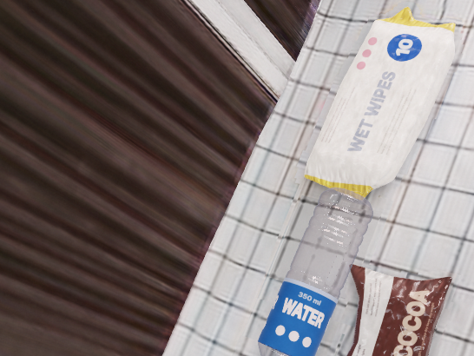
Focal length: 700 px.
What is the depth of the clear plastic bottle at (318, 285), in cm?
72.5
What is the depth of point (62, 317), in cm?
76.5
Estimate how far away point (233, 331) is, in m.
0.802
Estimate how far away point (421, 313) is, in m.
0.669
